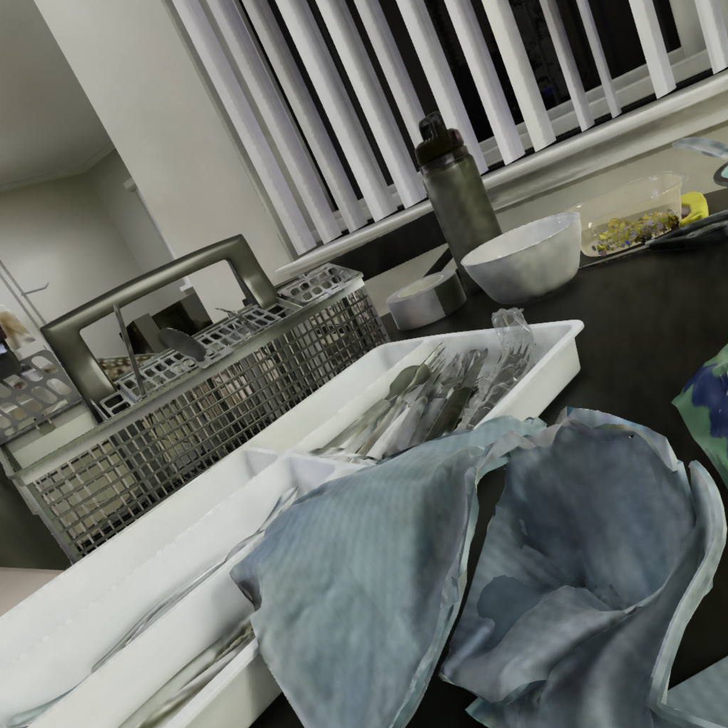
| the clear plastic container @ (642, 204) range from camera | 725 millimetres |
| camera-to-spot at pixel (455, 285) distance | 871 millimetres |
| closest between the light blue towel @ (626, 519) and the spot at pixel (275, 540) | the light blue towel @ (626, 519) |
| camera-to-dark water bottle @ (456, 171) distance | 838 millimetres |
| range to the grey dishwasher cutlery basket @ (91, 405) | 619 millimetres |
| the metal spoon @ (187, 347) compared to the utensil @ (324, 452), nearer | the utensil |
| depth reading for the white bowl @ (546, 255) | 686 millimetres |
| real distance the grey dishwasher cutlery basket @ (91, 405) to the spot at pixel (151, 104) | 1040 millimetres |
